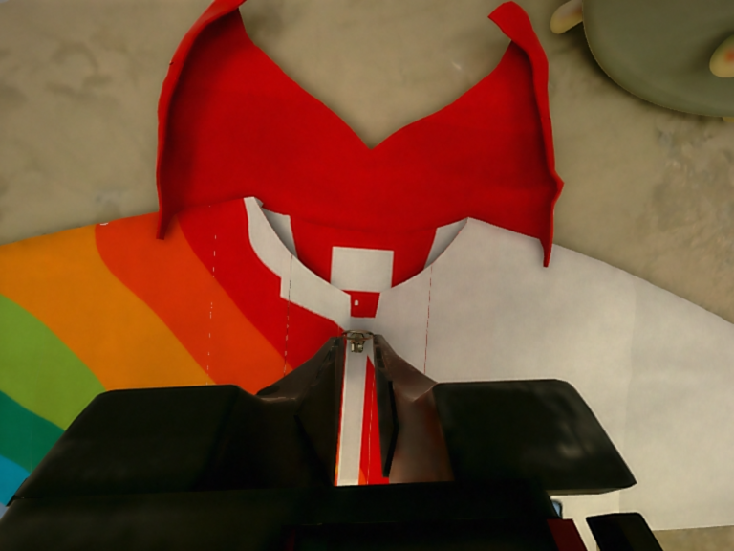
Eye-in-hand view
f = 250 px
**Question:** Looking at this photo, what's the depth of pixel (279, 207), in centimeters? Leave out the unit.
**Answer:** 16.1

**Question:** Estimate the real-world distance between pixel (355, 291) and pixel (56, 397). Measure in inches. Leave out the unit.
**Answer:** 7.5

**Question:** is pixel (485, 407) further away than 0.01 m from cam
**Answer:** yes

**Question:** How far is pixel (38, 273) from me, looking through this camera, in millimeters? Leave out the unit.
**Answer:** 150

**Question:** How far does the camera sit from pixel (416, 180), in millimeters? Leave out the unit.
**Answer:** 165

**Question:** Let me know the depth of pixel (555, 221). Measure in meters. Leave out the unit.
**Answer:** 0.187

